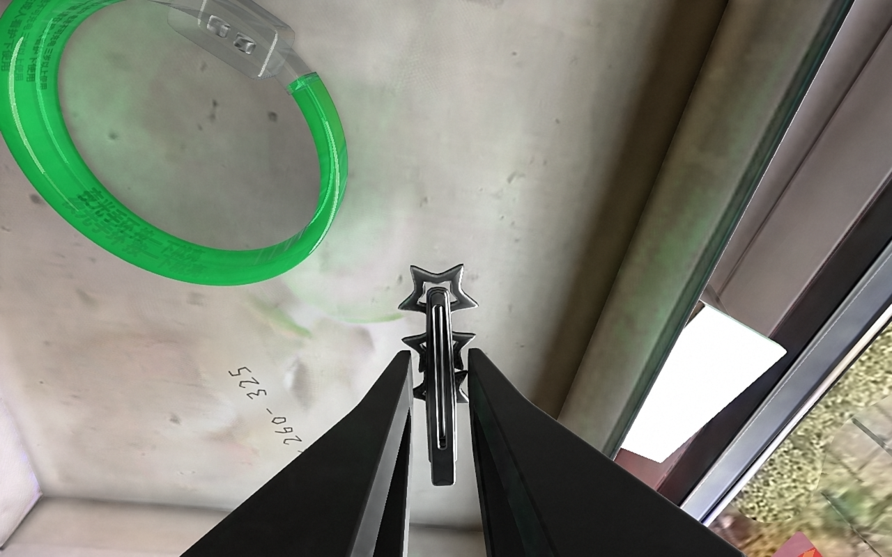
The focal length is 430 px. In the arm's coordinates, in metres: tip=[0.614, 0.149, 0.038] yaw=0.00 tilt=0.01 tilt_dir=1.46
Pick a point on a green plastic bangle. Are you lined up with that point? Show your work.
Green plastic bangle: at (40, 118)
Spot straight below the gripper: (437, 303)
Offset right in the image ≈ -0.094 m
Offset up in the image ≈ 0.062 m
Image right, in the arm's axes = (cos(yaw), sin(yaw)) = (cos(0.00), sin(0.00)) = (1.000, 0.000)
Image up, in the arm's axes = (-sin(yaw), cos(yaw)) = (0.000, 1.000)
Move = offset right × image right + offset up × image up = -0.094 × (1.000, 0.000) + 0.062 × (0.000, 1.000) = (-0.094, 0.062) m
Target = tip + move = (0.614, 0.149) + (-0.094, 0.062) = (0.520, 0.211) m
Distance to move = √((-0.094)² + 0.062²) = 0.113 m
Lined up (within 0.02 m)? 0.113 ≥ 0.02, so no
